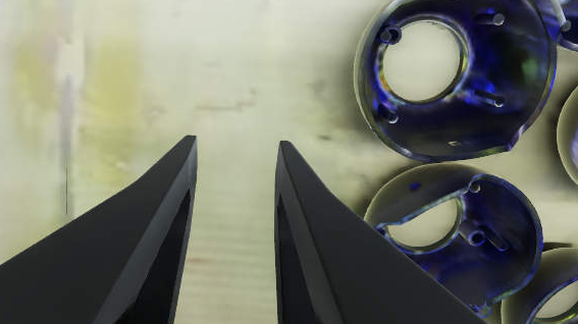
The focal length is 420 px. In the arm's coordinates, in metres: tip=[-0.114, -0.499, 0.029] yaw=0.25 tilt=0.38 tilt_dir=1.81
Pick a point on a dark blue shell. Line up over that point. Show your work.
Dark blue shell: at (501, 18)
Spot straight below the gripper: (241, 105)
Offset right in the image: about 0.089 m
Offset up in the image: about 0.042 m
Image right, in the arm's axes = (cos(yaw), sin(yaw)) = (cos(0.25), sin(0.25)) = (0.969, 0.247)
Image up, in the arm's axes = (-sin(yaw), cos(yaw)) = (-0.247, 0.969)
Move = offset right * image right + offset up * image up = 0.089 * (0.969, 0.247) + 0.042 * (-0.247, 0.969) = (0.076, 0.063) m
New position = tip + move = (-0.114, -0.499) + (0.076, 0.063) = (-0.038, -0.436) m
Length of the move = sqrt(0.076^2 + 0.063^2) = 0.099 m
Lined up before moving (within 0.02 m)? 0.099 >= 0.02, so no
